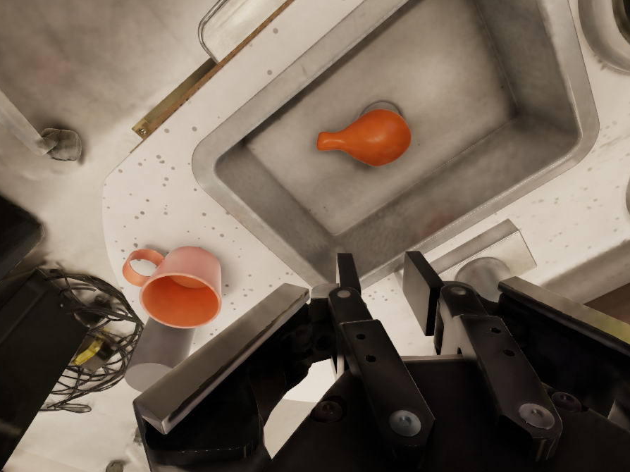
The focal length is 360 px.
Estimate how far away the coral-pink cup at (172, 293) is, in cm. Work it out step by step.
True size ≈ 5.9 cm
Endpoints: (170, 252), (174, 327)
Size in the image = sqrt((174 - 170)^2 + (327 - 252)^2) = 75 px
Distance = focal length * true size / size in the image = 360 * 5.9 / 75 = 28.3 cm
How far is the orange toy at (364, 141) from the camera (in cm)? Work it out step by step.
True size ≈ 4.2 cm
Endpoints: (355, 120), (375, 166)
Size in the image = sqrt((375 - 355)^2 + (166 - 120)^2) = 50 px
Distance = focal length * true size / size in the image = 360 * 4.2 / 50 = 30.2 cm
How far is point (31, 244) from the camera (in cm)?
84.5
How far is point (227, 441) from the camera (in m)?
0.07
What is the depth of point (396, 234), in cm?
32.7
